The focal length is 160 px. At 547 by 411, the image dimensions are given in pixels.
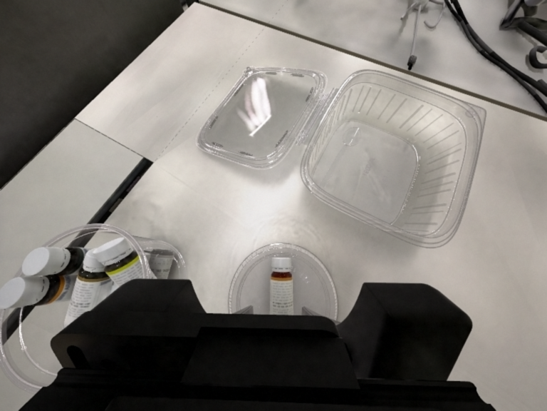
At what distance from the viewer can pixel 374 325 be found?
0.135 ft

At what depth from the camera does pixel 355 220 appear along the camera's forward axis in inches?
8.05

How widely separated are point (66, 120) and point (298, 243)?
445mm

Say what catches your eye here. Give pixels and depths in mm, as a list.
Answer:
- clear plastic container (385,182): 216 mm
- bottle (285,282): 163 mm

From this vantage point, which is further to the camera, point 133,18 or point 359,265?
point 133,18

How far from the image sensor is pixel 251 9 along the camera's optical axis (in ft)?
1.053

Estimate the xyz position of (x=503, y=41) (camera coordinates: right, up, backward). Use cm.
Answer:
(40.3, 28.7, -27.8)

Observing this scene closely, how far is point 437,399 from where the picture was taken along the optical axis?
2.8 cm

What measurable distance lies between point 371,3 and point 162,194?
528mm

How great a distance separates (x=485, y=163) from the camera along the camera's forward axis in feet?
0.721

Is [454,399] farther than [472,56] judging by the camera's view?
No

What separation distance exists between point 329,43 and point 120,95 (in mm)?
377

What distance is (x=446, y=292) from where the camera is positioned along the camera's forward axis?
0.591 ft

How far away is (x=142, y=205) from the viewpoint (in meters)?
0.219

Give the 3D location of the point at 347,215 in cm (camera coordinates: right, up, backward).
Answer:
(9.6, -1.3, -20.6)

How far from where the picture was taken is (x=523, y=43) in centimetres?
27.6

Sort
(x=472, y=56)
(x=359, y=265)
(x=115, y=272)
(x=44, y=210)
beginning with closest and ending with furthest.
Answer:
(x=115, y=272) < (x=359, y=265) < (x=44, y=210) < (x=472, y=56)

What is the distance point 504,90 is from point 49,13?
67.8 centimetres
